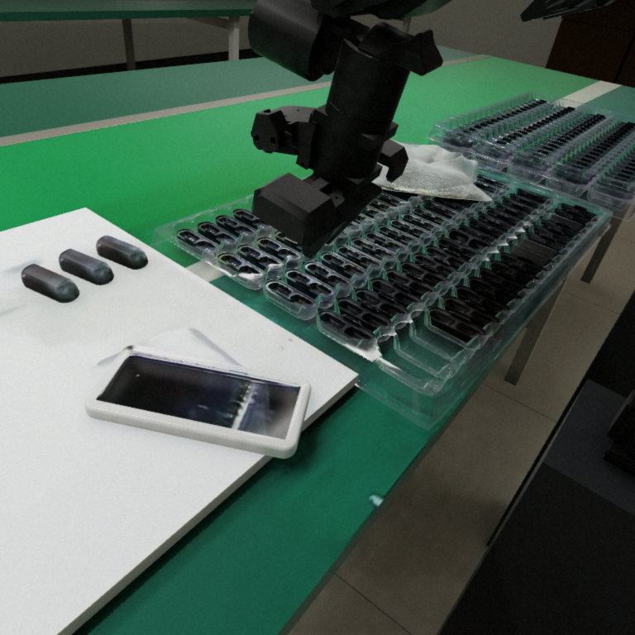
Q: does the spot at pixel (x=402, y=68) sit further than 280 mm away from the lens
Yes or no?
A: Yes
Q: does the phone located at (x=232, y=400) sit further than 900 mm away from the lens
Yes or no?
A: No
Q: does the tray located at (x=442, y=131) sit further than 650 mm away from the lens
Yes or no?
A: Yes
Q: does the spot at pixel (x=78, y=546) sit further than 200 mm away from the lens
Yes or no?
A: Yes
Q: does the spot at pixel (x=417, y=140) sit further than 2500 mm away from the lens
Yes or no?
A: No
Q: does the spot at pixel (x=445, y=91) sit further than 3000 mm away from the lens
Yes or no?
A: No
Q: Depth to the spot at pixel (x=613, y=489), please. Answer in millimeters.
A: Approximately 405 mm
